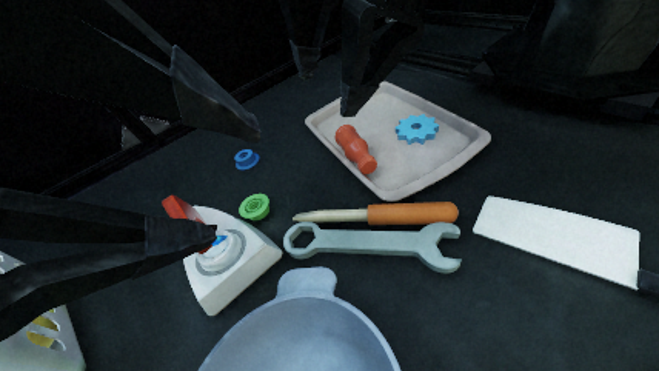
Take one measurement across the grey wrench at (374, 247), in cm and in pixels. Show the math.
True size: about 13.8 cm
Edges: (284, 247), (438, 247)
Apparent size = 438 - 284 = 154 px
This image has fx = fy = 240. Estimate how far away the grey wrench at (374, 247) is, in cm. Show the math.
Depth = focal length * true size / apparent size = 240 * 13.8 / 154 = 21.5 cm
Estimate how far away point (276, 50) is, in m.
0.48
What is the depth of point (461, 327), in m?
0.17
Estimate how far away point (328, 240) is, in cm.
22.5
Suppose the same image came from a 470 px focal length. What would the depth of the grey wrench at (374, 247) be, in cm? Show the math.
Depth = focal length * true size / apparent size = 470 * 13.8 / 154 = 42.1 cm
